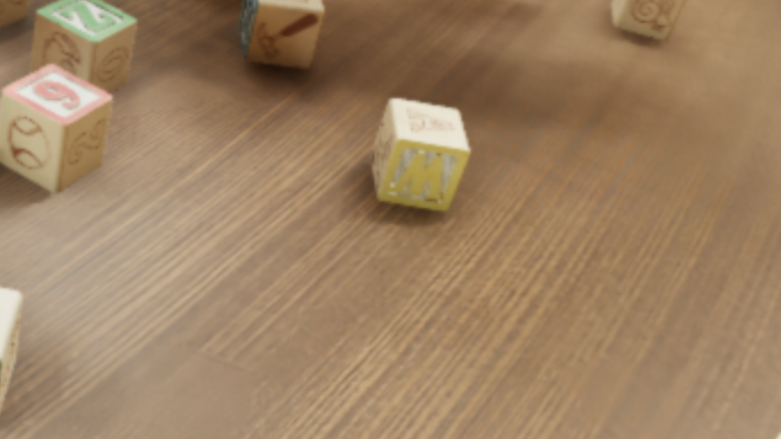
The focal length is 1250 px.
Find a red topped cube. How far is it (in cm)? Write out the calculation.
Pixel: (42, 108)
Edges: (0, 100), (102, 154)
Size in the image = √((102 − 0)² + (154 − 100)²) = 115 px
Real size ≈ 4.4 cm
Depth = focal length × real size / size in the image = 1250 × 4.4 / 115 = 47.8 cm
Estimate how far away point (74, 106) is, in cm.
44.9
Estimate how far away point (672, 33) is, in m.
0.684
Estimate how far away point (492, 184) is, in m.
0.528
